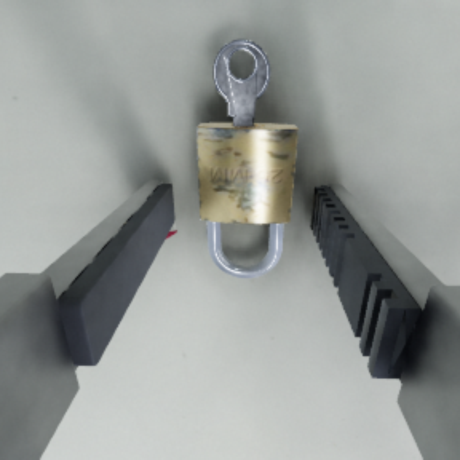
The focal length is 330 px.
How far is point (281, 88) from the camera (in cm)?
8.0
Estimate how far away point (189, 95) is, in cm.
8.2
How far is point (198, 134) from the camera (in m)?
0.077
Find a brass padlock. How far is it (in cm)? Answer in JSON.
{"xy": [237, 186], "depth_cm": 8.0}
